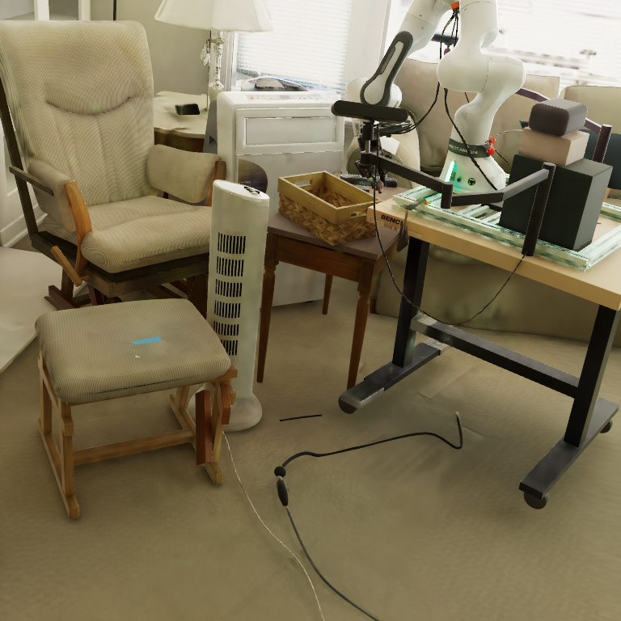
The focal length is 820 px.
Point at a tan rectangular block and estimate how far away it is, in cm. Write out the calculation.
Location: (538, 143)
Endpoints: (521, 136), (584, 151)
Apparent span = sqrt((584 - 521)**2 + (151 - 136)**2) = 65 px
Actual span ~ 17.8 cm
Distance from the camera = focal length * actual span / apparent span = 820 * 17.8 / 65 = 224.6 cm
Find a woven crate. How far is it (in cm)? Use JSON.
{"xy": [315, 209], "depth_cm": 250.4}
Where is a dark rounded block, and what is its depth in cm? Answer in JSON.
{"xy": [548, 113], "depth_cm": 205.8}
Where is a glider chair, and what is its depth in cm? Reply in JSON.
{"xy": [130, 243], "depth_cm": 259.0}
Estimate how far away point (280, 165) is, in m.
3.02
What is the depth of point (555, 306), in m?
3.28
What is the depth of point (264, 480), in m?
2.38
